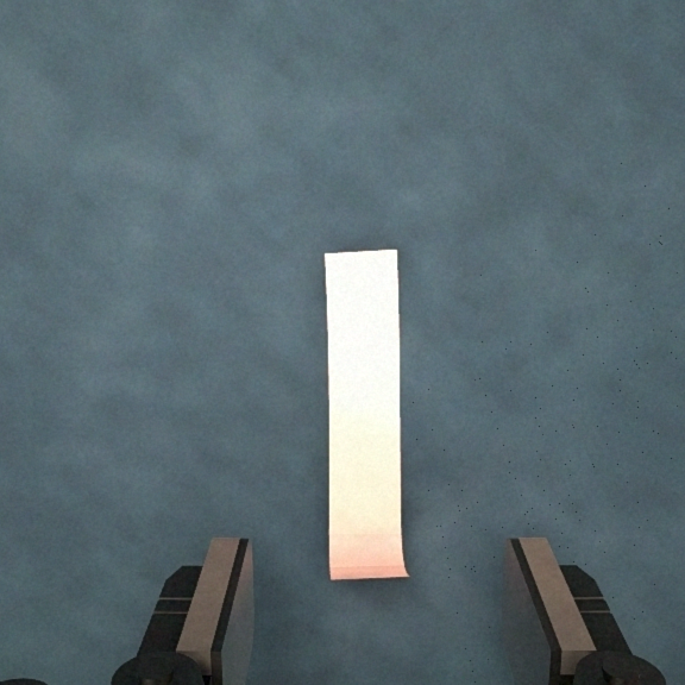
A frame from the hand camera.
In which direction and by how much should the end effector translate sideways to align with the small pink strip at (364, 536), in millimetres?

left 2 mm

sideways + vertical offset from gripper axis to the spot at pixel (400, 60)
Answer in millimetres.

right 5 mm and up 93 mm

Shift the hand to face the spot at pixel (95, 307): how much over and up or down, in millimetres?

left 59 mm and up 43 mm

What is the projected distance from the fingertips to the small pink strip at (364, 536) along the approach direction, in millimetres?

26 mm

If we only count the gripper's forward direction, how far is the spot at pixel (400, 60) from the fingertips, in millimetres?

54 mm

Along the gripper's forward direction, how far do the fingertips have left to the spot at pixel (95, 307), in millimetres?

42 mm

